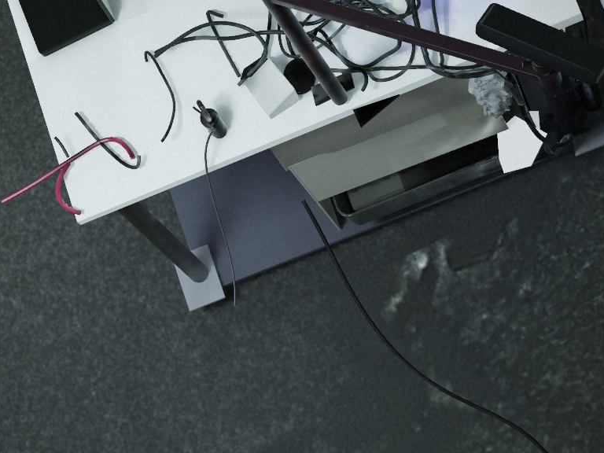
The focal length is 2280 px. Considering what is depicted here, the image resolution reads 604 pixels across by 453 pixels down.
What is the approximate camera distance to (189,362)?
4506 mm

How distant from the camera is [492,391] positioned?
4352mm

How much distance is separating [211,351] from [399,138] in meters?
0.672

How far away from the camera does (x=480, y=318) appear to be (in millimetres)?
4394

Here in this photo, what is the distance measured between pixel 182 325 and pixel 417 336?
18.66 inches

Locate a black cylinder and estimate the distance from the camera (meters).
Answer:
[222,133], 3.775 meters

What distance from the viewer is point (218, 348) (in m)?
4.500

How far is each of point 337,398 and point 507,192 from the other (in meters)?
0.519

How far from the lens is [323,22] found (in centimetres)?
378.4

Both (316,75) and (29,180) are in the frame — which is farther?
(29,180)

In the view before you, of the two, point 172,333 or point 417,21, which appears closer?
point 417,21

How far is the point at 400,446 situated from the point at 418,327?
234 millimetres

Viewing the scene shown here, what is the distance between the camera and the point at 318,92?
375.7 cm

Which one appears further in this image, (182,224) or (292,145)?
(182,224)

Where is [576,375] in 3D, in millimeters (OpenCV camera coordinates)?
(520, 282, 4322)

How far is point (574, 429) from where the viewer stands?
14.099 ft

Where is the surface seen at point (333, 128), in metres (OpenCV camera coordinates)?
(0.054, -0.170, 3.957)

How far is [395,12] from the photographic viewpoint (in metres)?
3.764
